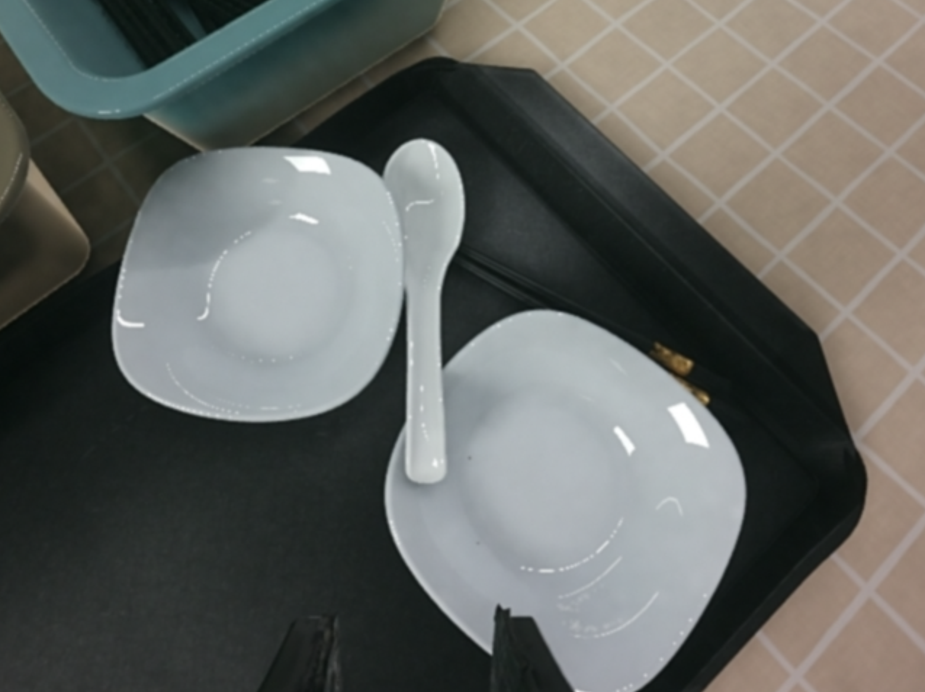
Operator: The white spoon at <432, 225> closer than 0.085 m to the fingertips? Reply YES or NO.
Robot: NO
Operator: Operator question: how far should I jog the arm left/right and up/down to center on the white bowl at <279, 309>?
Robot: 0.064 m left and 0.022 m up to line up with the white bowl at <279, 309>.
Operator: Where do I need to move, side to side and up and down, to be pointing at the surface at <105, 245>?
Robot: 0.162 m left and 0.050 m up, roughly.
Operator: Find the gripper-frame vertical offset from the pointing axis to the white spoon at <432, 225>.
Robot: The gripper's vertical error to the white spoon at <432, 225>, expressed in its own frame, is 0.062 m up.
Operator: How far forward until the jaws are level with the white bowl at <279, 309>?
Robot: About 0.151 m.
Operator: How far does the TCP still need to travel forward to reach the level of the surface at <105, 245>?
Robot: Still 0.176 m.
